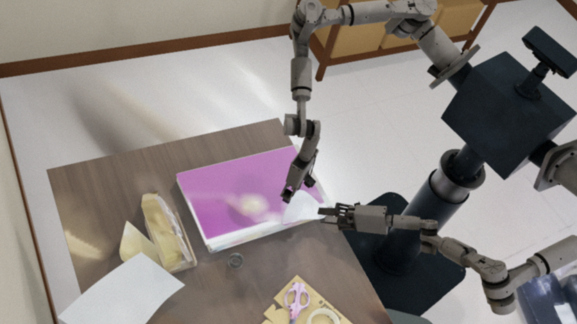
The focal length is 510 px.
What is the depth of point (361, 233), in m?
2.29
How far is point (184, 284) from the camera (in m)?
1.39
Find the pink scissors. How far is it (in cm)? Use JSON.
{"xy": [292, 311], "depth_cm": 144.2}
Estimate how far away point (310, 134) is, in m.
1.35
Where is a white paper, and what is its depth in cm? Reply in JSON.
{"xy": [138, 283], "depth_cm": 134.6}
